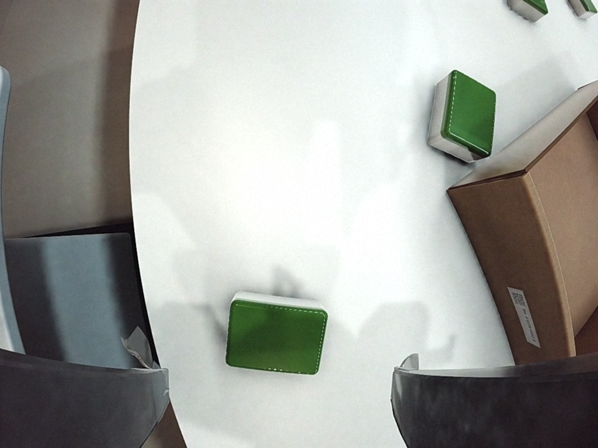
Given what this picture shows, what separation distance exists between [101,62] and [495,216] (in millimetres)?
1235

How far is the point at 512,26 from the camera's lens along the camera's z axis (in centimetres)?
16.9

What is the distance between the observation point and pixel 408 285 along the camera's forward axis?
157 mm

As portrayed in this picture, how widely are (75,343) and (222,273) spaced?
1.482 feet

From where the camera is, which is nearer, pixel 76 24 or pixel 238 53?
pixel 238 53

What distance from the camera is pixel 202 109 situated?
147 mm

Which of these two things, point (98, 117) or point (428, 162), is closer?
point (428, 162)

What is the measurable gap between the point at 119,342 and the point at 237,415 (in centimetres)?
55.3

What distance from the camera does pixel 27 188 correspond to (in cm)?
80.9

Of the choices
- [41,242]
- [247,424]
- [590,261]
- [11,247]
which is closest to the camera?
[247,424]

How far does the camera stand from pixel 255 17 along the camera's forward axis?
14.9 centimetres

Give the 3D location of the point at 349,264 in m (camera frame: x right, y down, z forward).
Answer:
(0.026, 0.021, 0.154)

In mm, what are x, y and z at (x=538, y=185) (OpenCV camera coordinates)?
(167, -27, 165)

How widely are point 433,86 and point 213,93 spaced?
129mm

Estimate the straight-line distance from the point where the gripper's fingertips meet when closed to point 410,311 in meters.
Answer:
0.10

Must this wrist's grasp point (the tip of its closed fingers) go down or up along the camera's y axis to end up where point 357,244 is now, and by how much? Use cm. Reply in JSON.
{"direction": "up", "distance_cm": 3.6}

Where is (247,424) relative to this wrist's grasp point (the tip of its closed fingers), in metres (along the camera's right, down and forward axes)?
(-0.023, 0.069, 0.067)

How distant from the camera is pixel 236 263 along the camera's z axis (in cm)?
14.8

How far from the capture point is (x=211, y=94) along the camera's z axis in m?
0.15

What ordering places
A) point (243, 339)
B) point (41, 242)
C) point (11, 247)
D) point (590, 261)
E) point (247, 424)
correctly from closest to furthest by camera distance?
point (243, 339) < point (247, 424) < point (590, 261) < point (11, 247) < point (41, 242)

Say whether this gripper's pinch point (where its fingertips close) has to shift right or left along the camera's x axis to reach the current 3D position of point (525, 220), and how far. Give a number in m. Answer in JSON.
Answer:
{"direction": "right", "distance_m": 0.104}

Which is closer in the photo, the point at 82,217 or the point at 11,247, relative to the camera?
the point at 11,247

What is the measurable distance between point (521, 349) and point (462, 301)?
2.34 inches

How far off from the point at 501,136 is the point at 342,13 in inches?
5.10

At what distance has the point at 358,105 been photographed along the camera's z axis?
155 mm

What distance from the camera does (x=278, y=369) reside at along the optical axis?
127 mm

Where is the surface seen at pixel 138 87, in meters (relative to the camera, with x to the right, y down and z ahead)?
(-0.090, -0.077, 0.143)
